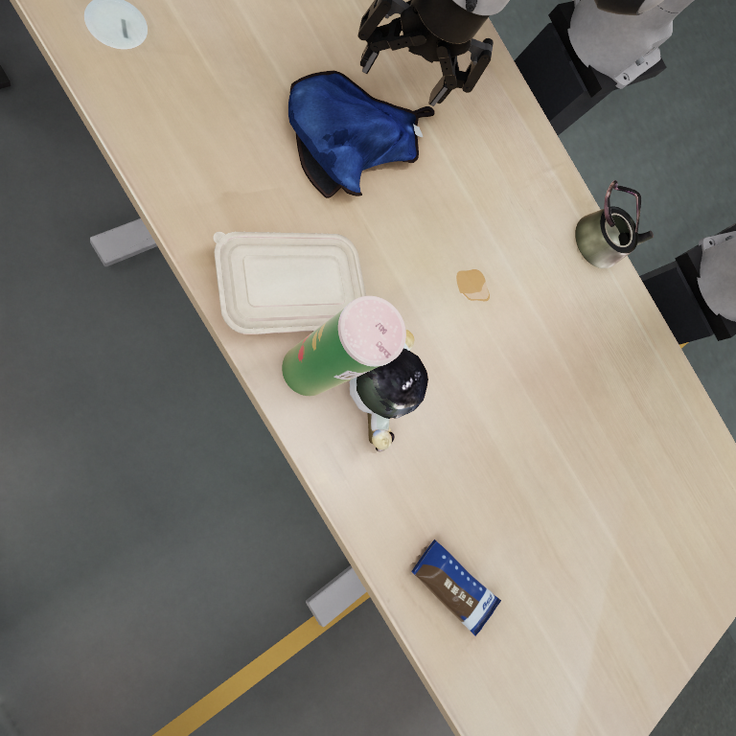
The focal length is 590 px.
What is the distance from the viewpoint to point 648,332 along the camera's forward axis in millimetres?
1006

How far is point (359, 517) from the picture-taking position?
0.735m

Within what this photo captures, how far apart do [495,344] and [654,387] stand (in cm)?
31.6

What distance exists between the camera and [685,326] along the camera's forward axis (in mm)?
1104

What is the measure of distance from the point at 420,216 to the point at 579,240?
0.954 feet

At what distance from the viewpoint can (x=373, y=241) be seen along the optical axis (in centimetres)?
82.6

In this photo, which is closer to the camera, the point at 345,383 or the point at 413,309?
the point at 345,383

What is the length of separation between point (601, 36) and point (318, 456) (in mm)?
870

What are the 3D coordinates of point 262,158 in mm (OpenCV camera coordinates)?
(-141, -278, 784)

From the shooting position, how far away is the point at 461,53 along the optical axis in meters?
0.657

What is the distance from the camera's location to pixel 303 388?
2.322 feet

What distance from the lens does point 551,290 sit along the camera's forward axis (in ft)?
3.079

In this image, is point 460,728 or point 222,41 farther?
point 222,41

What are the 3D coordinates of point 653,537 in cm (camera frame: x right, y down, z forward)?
(44.2, 26.2, 91.6)

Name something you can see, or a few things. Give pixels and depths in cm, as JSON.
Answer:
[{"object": "white round disc", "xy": [111, 22], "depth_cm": 73.9}, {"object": "green cylindrical pot", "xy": [604, 243], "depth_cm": 94.1}, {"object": "blue snack packet", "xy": [445, 587], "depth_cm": 72.8}, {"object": "green chips can", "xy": [316, 358], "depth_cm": 62.2}, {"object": "blue cloth", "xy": [344, 132], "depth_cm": 75.5}]

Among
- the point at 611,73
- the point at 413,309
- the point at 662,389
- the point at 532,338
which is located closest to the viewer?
the point at 413,309

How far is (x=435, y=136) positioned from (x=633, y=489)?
62.8 centimetres

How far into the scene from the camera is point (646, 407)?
0.968 m
